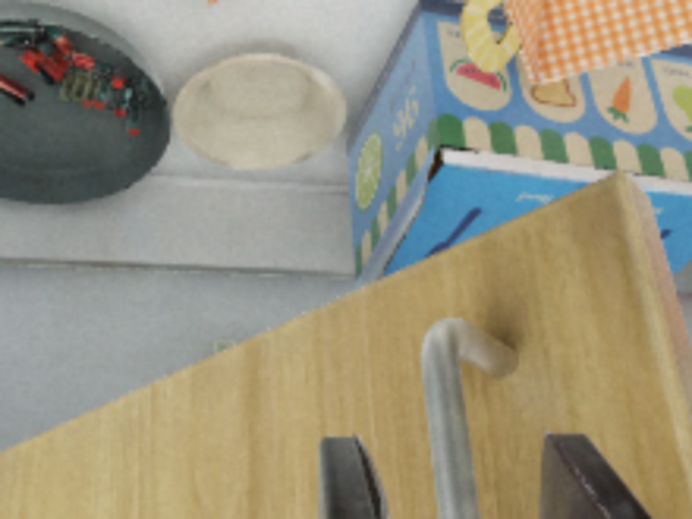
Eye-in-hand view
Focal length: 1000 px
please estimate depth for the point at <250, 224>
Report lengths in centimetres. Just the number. 103
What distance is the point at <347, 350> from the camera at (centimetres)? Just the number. 27
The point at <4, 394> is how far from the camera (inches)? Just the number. 35
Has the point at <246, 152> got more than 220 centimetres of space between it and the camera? Nope
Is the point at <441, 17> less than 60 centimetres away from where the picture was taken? Nope
